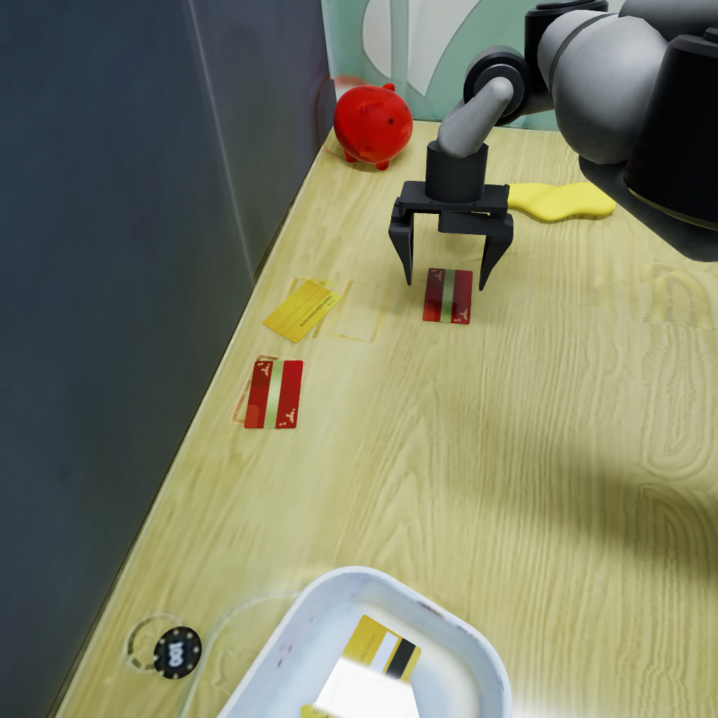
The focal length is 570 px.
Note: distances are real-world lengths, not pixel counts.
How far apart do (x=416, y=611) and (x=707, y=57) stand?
388 mm

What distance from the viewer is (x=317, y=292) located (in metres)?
0.702

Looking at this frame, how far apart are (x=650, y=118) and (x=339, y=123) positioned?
0.626m

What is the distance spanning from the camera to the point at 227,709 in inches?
15.27

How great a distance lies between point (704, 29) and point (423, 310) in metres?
0.446

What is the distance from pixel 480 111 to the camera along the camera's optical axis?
47.9 centimetres

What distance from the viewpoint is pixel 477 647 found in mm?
412

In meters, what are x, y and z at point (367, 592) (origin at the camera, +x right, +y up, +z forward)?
(0.007, -0.188, 0.461)

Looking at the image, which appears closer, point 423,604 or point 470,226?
point 423,604

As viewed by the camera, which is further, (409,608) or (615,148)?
(409,608)

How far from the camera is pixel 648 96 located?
266mm

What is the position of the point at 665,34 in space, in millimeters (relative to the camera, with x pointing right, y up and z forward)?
(140, 149, 262)

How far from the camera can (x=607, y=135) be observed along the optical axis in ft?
0.927

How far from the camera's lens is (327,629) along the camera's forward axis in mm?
473

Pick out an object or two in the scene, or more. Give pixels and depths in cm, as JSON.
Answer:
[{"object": "yellow credit card", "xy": [295, 310], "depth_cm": 68.6}, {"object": "red piggy bank", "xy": [359, 127], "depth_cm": 78.7}, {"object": "black poker chip", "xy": [174, 662], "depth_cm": 46.4}, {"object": "white storage box", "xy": [313, 618], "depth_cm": 45.7}, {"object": "red credit card", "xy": [443, 292], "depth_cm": 69.1}]

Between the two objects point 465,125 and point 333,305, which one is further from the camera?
point 333,305

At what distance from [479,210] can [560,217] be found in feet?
0.873

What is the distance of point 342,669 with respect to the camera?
1.488 ft
